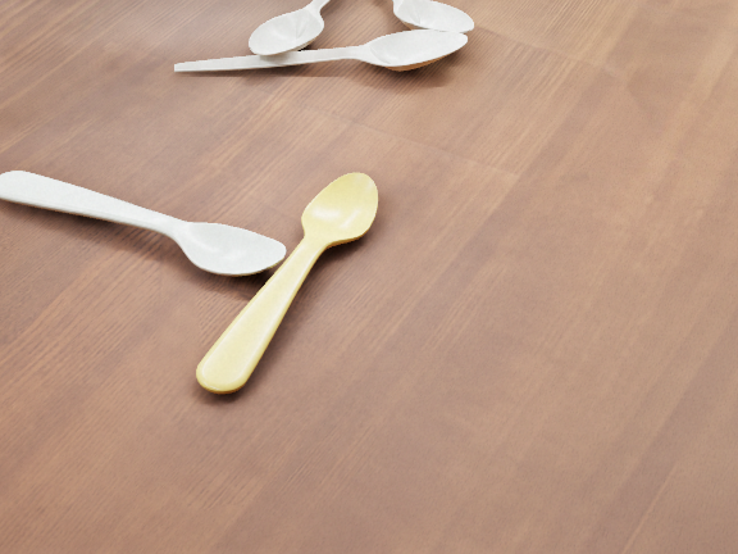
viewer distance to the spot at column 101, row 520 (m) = 0.516
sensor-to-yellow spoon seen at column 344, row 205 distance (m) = 0.668
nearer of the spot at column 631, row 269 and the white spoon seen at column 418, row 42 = spot at column 631, row 269
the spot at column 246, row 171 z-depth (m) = 0.695
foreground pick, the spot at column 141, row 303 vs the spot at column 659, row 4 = spot at column 141, row 303
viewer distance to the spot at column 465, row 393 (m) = 0.577
